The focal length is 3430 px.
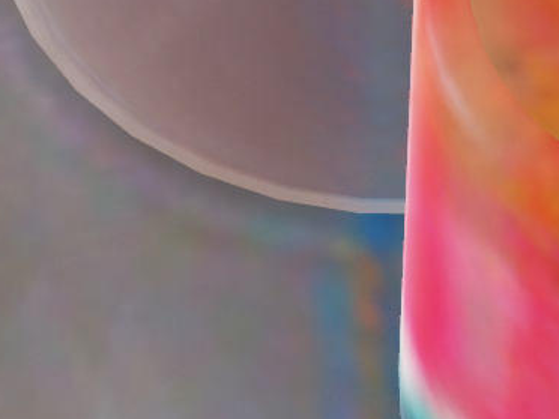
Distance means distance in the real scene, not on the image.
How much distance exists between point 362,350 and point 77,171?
3.6 cm

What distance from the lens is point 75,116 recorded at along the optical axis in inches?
14.07

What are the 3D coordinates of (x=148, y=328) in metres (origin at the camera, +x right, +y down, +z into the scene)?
(-0.013, 0.012, 0.342)

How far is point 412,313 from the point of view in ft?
0.69

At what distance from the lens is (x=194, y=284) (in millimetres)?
345

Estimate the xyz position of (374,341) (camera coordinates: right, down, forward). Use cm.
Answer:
(1.0, 1.3, 34.2)

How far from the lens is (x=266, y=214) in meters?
0.35

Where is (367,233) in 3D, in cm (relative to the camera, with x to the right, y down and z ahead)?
(0.9, 0.2, 35.0)

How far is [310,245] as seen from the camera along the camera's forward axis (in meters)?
0.35

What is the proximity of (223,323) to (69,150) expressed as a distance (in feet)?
0.09

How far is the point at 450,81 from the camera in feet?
0.61

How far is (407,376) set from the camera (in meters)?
0.22

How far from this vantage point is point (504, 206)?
7.33 inches

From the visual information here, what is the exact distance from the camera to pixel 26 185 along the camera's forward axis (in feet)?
1.16

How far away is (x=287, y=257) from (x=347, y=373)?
0.049 feet
